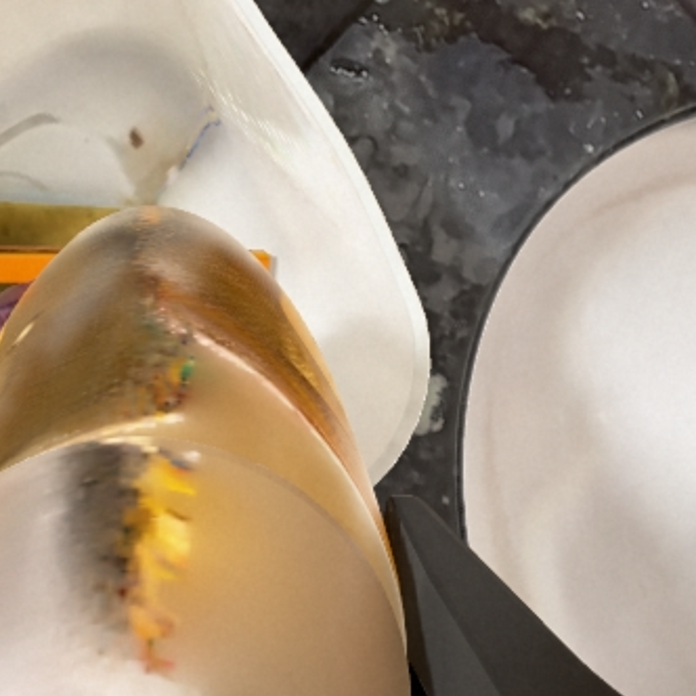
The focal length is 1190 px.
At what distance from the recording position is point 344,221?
25.0 centimetres

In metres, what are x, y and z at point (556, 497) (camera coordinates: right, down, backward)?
(0.082, 0.058, -0.505)

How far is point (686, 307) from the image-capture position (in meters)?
0.504

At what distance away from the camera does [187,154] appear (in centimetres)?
32.7

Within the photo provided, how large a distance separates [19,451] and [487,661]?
0.127 ft

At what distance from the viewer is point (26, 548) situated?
8.1 cm

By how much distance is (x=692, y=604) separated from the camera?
53.6 centimetres

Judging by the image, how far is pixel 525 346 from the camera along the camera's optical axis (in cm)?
47.7

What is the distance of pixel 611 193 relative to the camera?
446 mm

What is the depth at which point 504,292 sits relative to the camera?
449 millimetres

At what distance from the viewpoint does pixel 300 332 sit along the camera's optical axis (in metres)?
0.130

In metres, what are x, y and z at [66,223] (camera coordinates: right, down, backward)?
(-0.077, -0.034, -0.317)

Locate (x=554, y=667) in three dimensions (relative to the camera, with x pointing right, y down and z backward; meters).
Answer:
(0.013, 0.021, -0.085)
